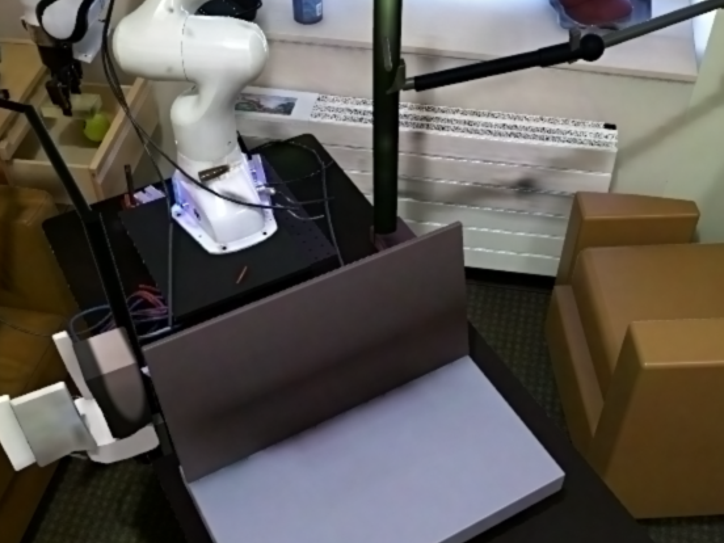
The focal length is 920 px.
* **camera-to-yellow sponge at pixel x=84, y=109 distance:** 2.1 meters
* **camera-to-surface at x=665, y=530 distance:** 2.2 meters
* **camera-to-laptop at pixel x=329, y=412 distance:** 1.4 meters
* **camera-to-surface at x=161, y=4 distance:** 1.5 meters
